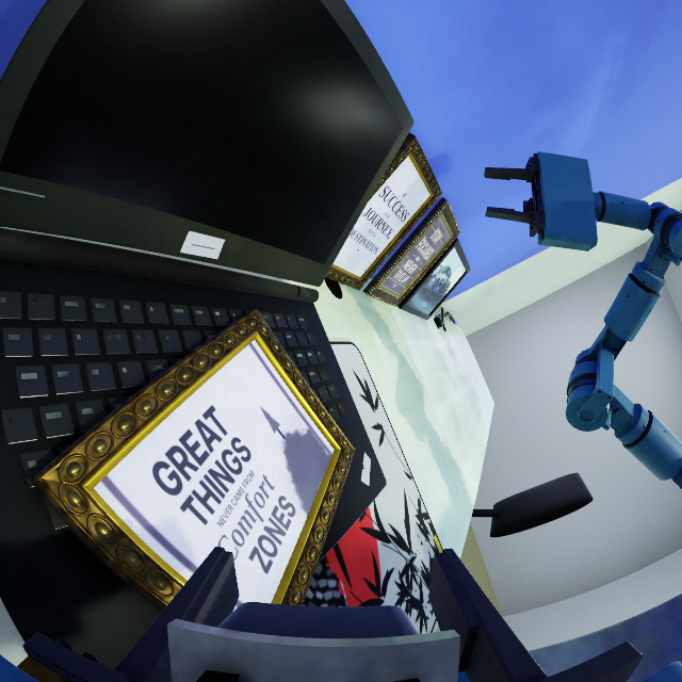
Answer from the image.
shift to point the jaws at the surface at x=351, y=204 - right: 13 millimetres, up: 237 millimetres
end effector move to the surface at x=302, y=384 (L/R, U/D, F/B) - left: 29 millimetres, up: 57 millimetres, forward: 175 millimetres
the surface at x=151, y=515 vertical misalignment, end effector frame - up: 6 millimetres
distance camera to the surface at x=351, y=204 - 337 millimetres
